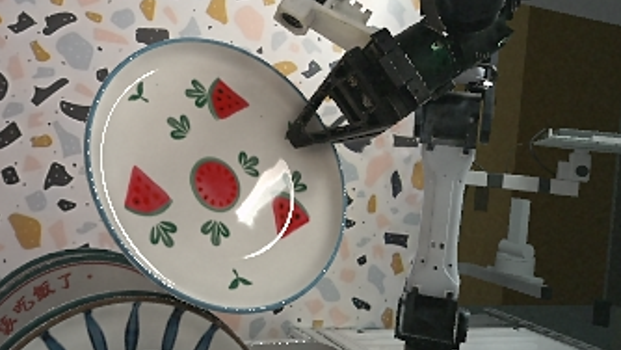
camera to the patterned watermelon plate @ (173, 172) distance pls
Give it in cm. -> 44.6 cm
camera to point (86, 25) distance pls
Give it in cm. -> 99.7 cm
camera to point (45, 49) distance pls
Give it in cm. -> 96.7 cm
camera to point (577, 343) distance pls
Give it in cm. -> 128.4 cm
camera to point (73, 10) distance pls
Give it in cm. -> 98.6 cm
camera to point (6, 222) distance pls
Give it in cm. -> 94.9 cm
